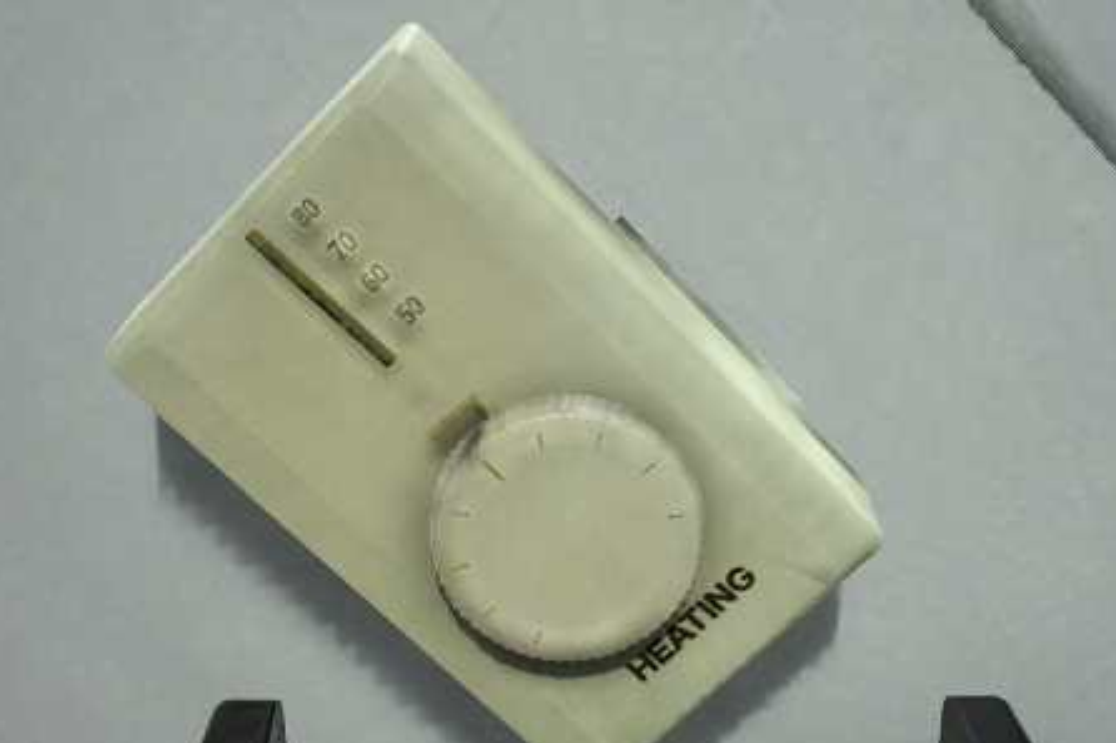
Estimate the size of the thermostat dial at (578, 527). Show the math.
Physical size: about 4.3 cm
Opposite edges: (430, 527), (703, 527)
Apparent size = 703 - 430 = 273 px
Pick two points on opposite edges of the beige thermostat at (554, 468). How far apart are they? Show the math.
Physical size: about 11.2 cm
Opposite edges: (250, 185), (755, 655)
Apparent size = sqrt((755 - 250)^2 + (655 - 185)^2) = 690 px
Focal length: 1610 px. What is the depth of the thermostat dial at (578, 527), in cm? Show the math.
Distance from the camera = focal length * physical size / apparent size = 1610 * 4.3 / 273 = 25.4 cm
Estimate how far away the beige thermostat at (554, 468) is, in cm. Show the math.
Distance from the camera = focal length * physical size / apparent size = 1610 * 11.2 / 690 = 26.1 cm
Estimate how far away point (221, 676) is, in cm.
31.7
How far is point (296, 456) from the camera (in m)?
0.258
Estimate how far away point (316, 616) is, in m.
0.313
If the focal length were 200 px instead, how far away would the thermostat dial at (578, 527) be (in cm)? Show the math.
Distance from the camera = focal length * physical size / apparent size = 200 * 4.3 / 273 = 3.2 cm
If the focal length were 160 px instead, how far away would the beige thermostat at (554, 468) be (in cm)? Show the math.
Distance from the camera = focal length * physical size / apparent size = 160 * 11.2 / 690 = 2.6 cm
